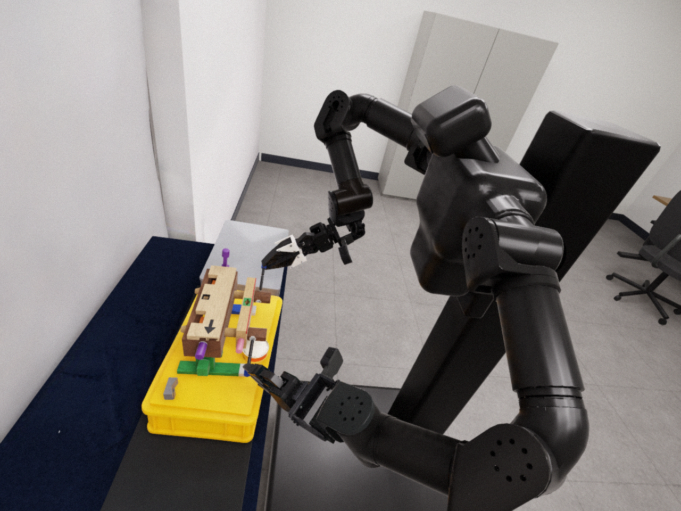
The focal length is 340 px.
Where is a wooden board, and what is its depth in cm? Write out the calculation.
Position in the image: (215, 305)
Opposite edges: (199, 300), (227, 307)
Size in the image = √((227 − 199)² + (307 − 300)²) = 29 px
Real size ≈ 7.6 cm
Distance = focal length × real size ÷ size in the image = 340 × 7.6 ÷ 29 = 89.1 cm
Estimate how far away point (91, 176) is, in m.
1.103
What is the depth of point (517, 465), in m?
0.389
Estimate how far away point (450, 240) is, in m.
0.679
